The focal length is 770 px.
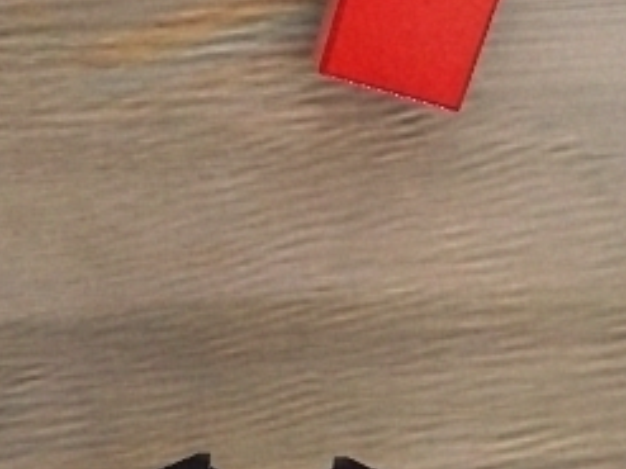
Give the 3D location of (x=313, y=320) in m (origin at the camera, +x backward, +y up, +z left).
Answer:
(-0.198, -0.022, 0.000)

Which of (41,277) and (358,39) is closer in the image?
(358,39)

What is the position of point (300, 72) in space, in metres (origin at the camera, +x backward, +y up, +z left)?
(-0.177, 0.038, 0.003)

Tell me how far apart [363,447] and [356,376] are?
0.071 ft

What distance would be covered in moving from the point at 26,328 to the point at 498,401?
12.5 centimetres

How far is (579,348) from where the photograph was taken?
0.203 meters

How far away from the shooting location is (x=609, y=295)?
19.8 centimetres

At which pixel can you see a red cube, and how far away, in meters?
(434, 41), 0.146 meters

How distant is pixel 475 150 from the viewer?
0.184 m

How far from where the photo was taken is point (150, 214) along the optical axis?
187 mm

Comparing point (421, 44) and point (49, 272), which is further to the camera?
point (49, 272)

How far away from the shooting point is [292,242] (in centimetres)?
19.1

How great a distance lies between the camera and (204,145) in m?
0.182

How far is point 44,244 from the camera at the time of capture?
18.9cm

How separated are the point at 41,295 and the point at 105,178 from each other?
0.117 feet

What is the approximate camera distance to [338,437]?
21.0 centimetres

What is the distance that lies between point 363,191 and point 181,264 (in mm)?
49
